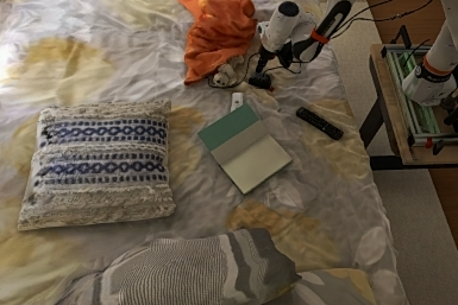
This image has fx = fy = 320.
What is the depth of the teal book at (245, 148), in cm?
126.3
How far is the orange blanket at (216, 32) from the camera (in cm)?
145.2
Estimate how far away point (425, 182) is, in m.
2.032
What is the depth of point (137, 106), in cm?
121.7
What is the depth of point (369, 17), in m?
2.662
